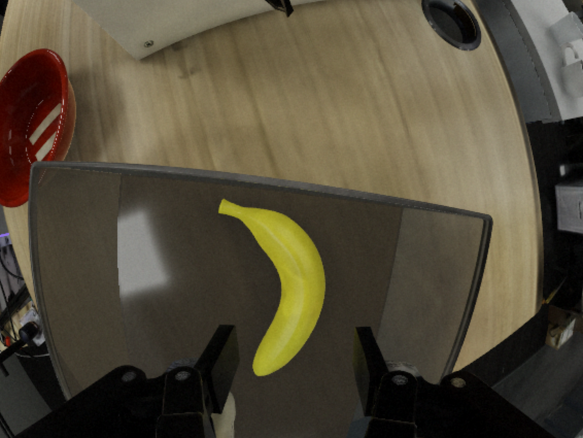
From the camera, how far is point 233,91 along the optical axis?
0.727 ft

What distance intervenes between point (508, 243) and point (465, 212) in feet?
0.749

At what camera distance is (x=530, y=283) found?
279 millimetres

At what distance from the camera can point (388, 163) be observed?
24.1 cm

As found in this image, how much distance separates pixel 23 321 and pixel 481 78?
3.036 ft

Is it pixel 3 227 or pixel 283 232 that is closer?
pixel 283 232

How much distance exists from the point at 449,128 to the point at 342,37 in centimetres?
14.6

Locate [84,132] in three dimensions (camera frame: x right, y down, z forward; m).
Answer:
(-0.214, -0.090, 0.211)

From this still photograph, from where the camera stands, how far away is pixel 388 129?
23.7cm

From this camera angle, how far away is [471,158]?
24.8cm

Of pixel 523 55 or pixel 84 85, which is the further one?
pixel 523 55

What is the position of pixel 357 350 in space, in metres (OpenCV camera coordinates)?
(0.027, 0.055, 0.100)

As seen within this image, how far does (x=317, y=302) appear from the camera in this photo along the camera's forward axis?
0.700 ft

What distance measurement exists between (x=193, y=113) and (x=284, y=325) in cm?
20.2

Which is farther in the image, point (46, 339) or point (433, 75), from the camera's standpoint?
point (433, 75)

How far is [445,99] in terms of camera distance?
9.37 inches

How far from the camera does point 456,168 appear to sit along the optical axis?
0.812 ft
